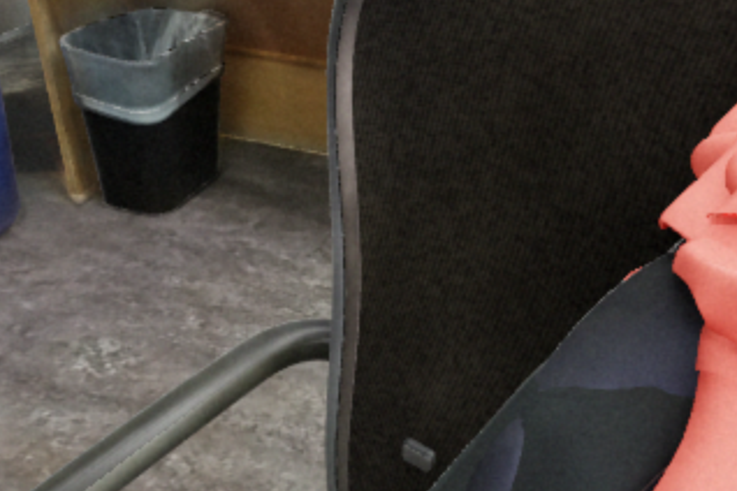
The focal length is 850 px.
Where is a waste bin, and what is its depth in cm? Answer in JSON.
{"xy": [117, 77], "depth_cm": 177.7}
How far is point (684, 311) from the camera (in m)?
0.294
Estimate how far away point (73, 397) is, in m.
1.469
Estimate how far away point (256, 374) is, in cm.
49.0
